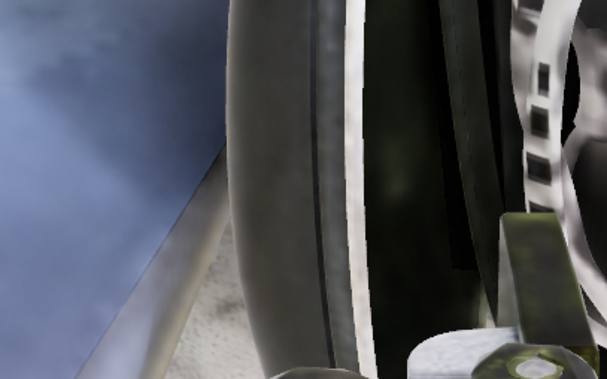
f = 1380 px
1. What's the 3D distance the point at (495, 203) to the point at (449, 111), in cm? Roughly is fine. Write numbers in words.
two centimetres
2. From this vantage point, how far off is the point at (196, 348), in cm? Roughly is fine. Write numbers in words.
thirty-seven centimetres
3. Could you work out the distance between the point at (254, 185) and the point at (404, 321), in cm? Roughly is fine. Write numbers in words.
eleven centimetres
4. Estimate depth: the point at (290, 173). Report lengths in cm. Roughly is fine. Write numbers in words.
twenty centimetres
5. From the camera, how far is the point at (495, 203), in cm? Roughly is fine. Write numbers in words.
twenty-eight centimetres
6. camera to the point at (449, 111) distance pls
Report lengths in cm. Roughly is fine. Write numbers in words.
twenty-seven centimetres
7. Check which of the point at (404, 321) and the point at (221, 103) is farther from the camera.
the point at (404, 321)
